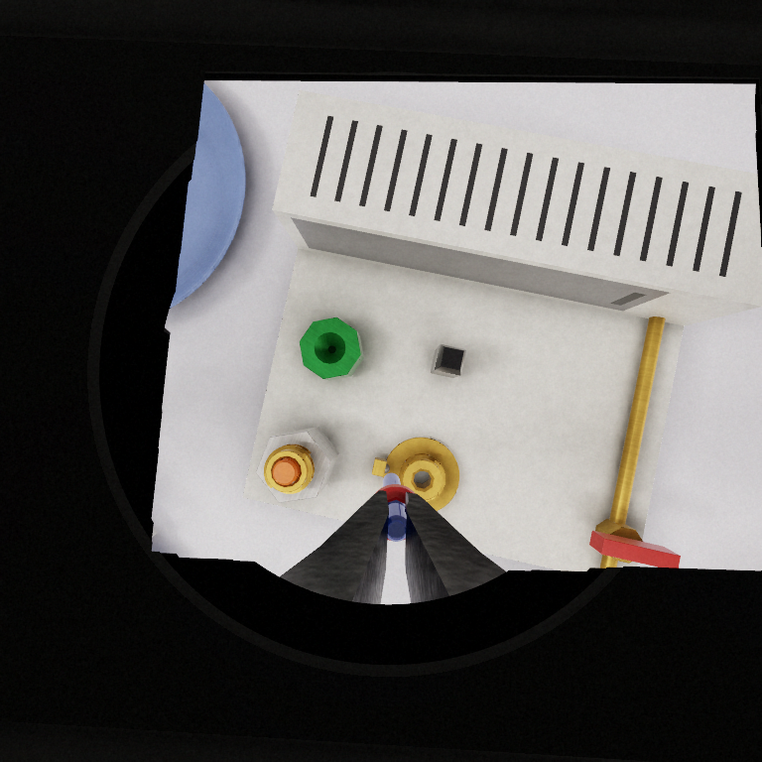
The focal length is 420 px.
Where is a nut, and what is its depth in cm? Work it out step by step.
Position in the image: (326, 335)
Edge pixels: (305, 331), (357, 366)
Apparent size = √((357 − 305)² + (366 − 331)²) = 63 px
Real size ≈ 3.4 cm
Depth = focal length × real size / apparent size = 420 × 3.4 / 63 = 22.7 cm
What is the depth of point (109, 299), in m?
0.01
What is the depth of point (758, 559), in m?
0.28
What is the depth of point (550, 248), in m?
0.19
